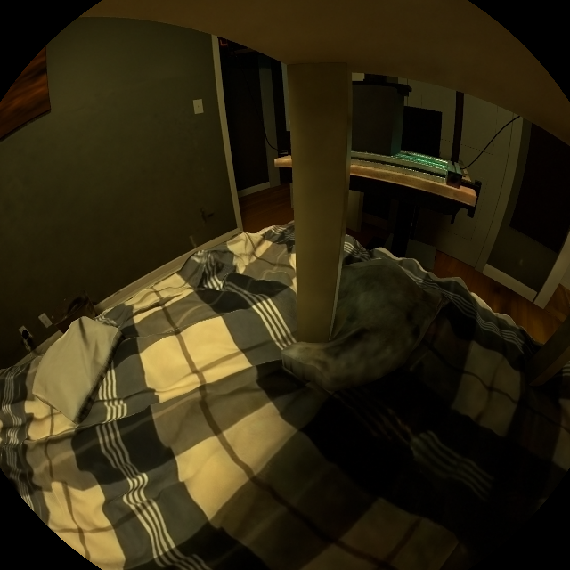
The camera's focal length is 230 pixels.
From where this photo was taken, how far away is the point at 362,93 (centimeters)? Format: JSON
=> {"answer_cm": 43.2}
What's the distance from my viewpoint to the point at 207,78 (centimeters)? Format: JSON
=> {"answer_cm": 116.6}
closer to camera: the point at 381,144 or the point at 287,532? Format: JSON
=> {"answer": "point at 287,532"}
which of the point at 144,272 and the point at 103,156 does the camera see from farther away
Format: JSON
=> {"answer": "point at 144,272"}
The point at 440,200 is how far from the camera (centimeters)? Format: JSON
=> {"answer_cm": 45.6}
